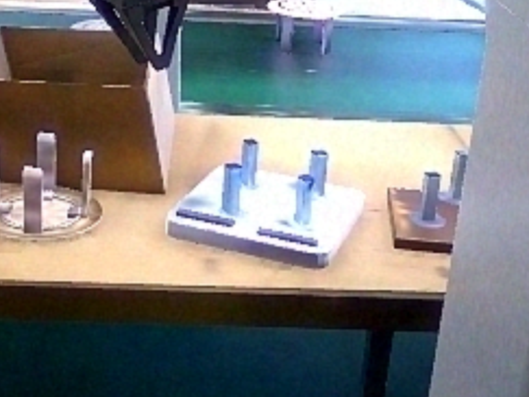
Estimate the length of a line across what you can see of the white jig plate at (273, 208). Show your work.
Physical size ≈ 14.8 cm
Opposite edges: (200, 183), (356, 218)
Size in the image = sqrt((356 - 200)^2 + (218 - 183)^2) = 160 px
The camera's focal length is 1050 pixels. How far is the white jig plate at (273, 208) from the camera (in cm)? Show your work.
Depth = focal length * physical size / size in the image = 1050 * 14.8 / 160 = 97.1 cm
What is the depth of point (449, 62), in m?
1.47
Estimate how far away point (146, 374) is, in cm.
208.1
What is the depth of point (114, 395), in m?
2.00
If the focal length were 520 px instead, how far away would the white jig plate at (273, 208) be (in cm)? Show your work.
Depth = focal length * physical size / size in the image = 520 * 14.8 / 160 = 48.1 cm
